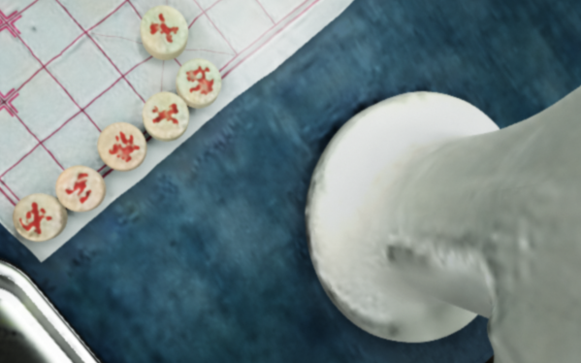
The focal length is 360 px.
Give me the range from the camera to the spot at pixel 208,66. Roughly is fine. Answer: The distance from the camera to the spot at pixel 208,66 is 0.20 m.
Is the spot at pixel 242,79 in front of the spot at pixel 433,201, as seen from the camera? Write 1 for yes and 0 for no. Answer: 0
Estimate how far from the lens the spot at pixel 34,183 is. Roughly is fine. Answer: The spot at pixel 34,183 lies at roughly 0.17 m from the camera.
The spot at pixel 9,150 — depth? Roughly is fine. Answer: The depth at the spot at pixel 9,150 is 0.17 m.
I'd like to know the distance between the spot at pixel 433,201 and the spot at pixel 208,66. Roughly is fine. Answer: The vector from the spot at pixel 433,201 to the spot at pixel 208,66 has a length of 0.13 m.
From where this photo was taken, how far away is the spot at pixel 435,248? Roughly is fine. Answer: From where the picture was taken, the spot at pixel 435,248 is about 0.16 m away.
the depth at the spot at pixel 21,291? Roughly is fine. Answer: Looking through the camera, the spot at pixel 21,291 is about 0.15 m away.
